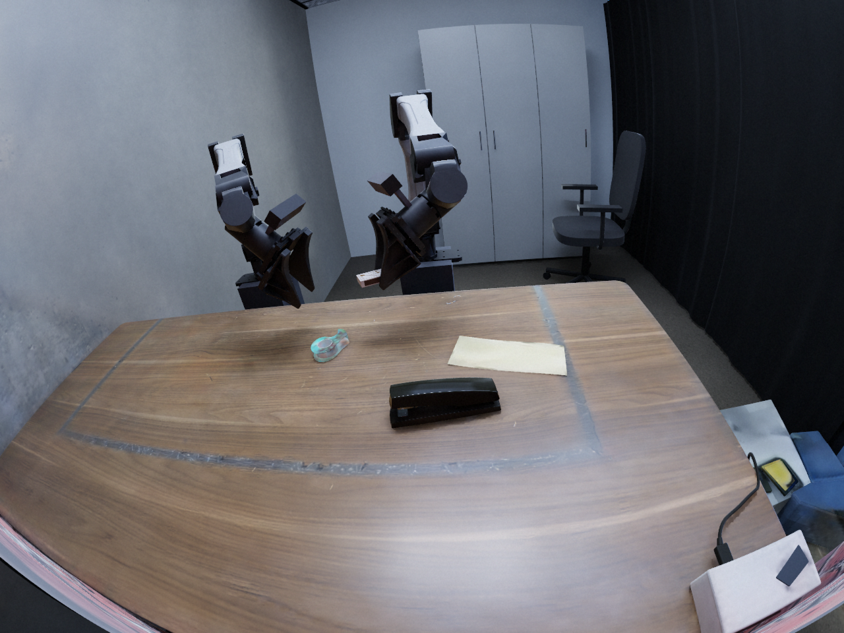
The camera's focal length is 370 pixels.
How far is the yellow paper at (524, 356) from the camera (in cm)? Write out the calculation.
Real size ≈ 19.1 cm
Edges: (453, 350), (565, 360)
Apparent size = √((565 − 453)² + (360 − 350)²) = 112 px
Distance from the camera = focal length × real size / apparent size = 370 × 19.1 / 112 = 63.1 cm
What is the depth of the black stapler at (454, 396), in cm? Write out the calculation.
Real size ≈ 14.5 cm
Edges: (390, 406), (497, 391)
Apparent size = √((497 − 390)² + (406 − 391)²) = 108 px
Distance from the camera = focal length × real size / apparent size = 370 × 14.5 / 108 = 49.7 cm
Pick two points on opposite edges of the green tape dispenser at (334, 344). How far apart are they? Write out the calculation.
Real size ≈ 7.5 cm
Edges: (312, 354), (348, 338)
Apparent size = √((348 − 312)² + (354 − 338)²) = 39 px
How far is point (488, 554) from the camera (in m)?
0.325
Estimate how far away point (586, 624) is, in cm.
23.7
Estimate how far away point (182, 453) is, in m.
0.477
